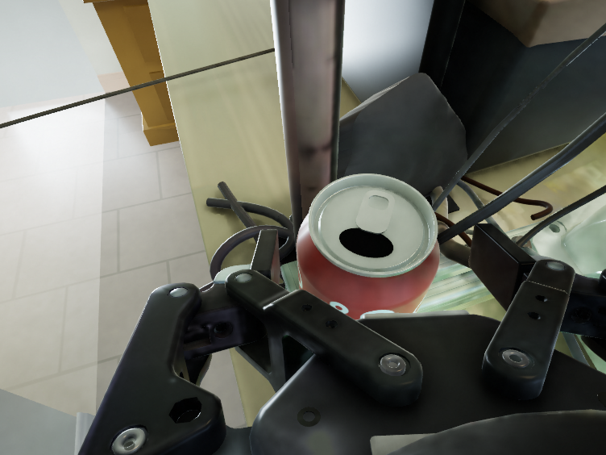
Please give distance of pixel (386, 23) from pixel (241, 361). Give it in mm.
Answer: 326
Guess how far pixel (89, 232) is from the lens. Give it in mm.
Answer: 1391
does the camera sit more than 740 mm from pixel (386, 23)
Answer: nope
